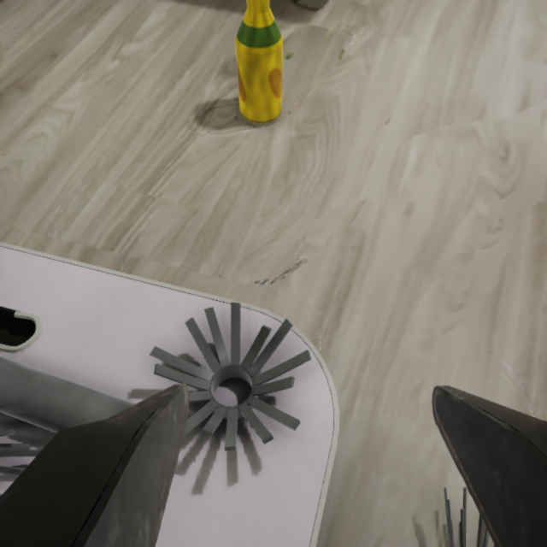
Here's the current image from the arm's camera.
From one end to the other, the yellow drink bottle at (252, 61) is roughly 0.143 m.
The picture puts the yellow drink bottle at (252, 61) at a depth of 0.610 m.
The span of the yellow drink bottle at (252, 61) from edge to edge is 0.059 m.
